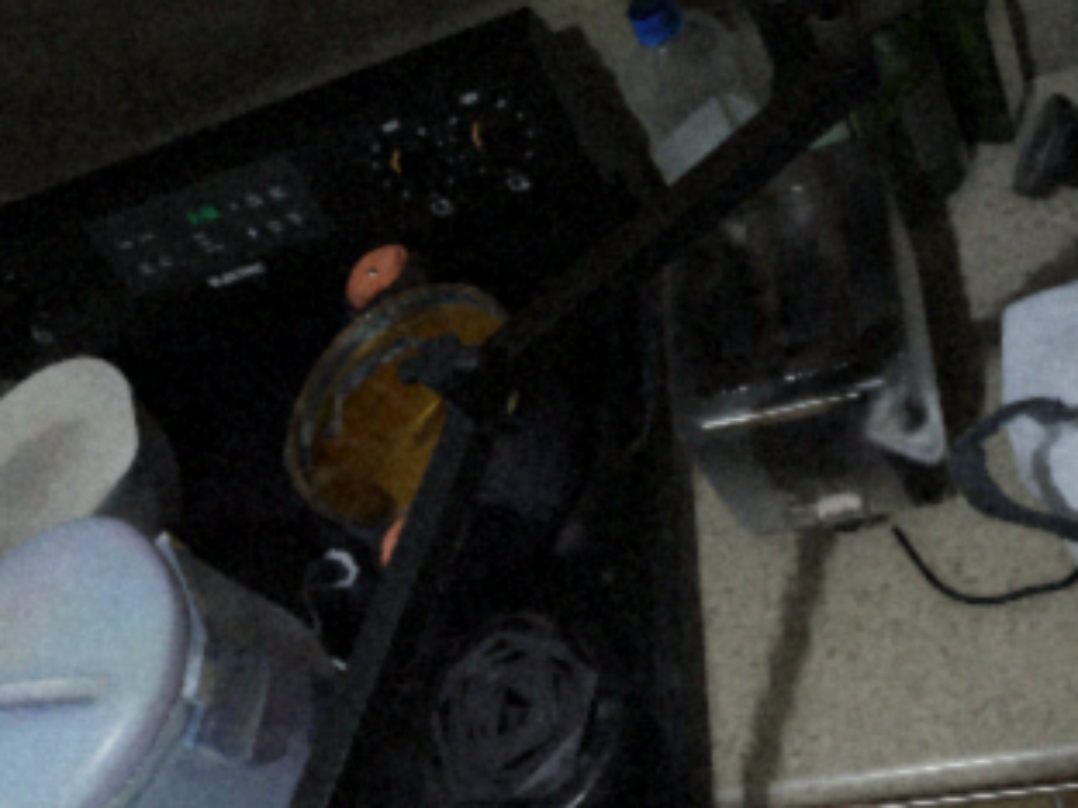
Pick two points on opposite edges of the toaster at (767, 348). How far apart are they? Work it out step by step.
True size ≈ 20.4 cm
Edges: (673, 365), (925, 321)
Size in pixels = √((925 − 673)² + (365 − 321)²) = 256 px
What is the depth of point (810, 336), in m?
0.864
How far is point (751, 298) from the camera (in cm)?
90.5
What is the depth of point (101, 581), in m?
0.864
